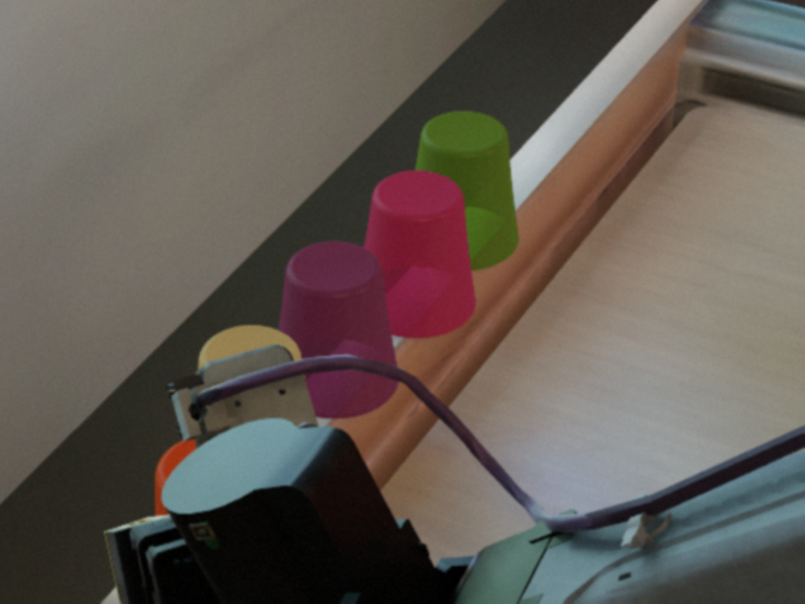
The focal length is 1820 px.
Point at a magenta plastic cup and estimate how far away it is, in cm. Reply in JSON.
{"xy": [406, 203], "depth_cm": 111.5}
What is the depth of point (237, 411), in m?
0.76
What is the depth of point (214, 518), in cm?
64.8
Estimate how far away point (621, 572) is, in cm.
59.1
